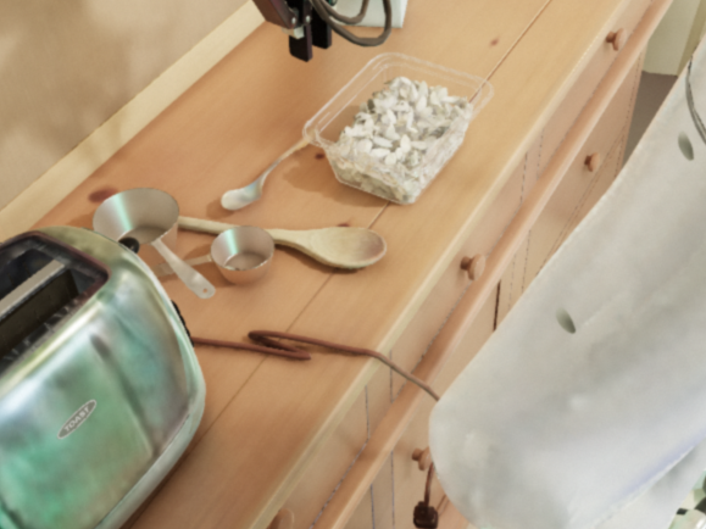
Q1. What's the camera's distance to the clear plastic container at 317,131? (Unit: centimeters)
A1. 97.2 cm.

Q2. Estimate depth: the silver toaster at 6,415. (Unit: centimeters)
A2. 59.5 cm.

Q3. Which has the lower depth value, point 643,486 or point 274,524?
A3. Point 643,486.

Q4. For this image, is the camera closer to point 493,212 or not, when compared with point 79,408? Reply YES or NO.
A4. NO.

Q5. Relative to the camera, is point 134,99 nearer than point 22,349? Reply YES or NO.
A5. NO.

